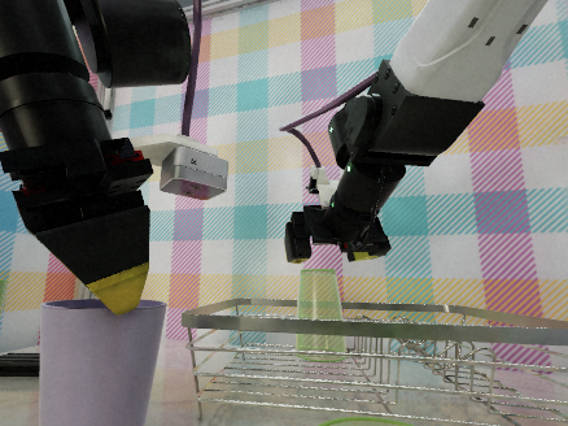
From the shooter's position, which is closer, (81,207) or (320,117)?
(81,207)

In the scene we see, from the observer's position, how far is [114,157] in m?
0.150

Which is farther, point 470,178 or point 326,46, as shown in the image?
point 326,46

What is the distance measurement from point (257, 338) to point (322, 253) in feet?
0.813

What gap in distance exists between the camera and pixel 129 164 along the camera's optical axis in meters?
0.152

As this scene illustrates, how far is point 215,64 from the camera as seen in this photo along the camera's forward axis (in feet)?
2.785

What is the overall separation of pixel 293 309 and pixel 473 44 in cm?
56.1

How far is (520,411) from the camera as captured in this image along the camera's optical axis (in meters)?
0.370

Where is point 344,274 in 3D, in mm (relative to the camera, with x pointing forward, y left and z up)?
(656, -128, -141)

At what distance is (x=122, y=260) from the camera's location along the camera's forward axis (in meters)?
0.156

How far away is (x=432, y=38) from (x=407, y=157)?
0.345ft

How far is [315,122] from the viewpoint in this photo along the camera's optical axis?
75.4cm

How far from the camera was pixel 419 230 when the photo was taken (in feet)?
2.148

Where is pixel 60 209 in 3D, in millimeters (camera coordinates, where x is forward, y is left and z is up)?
(150, 128, 2)

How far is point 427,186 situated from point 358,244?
36.6 centimetres

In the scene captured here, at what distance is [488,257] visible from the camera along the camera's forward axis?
62.2cm
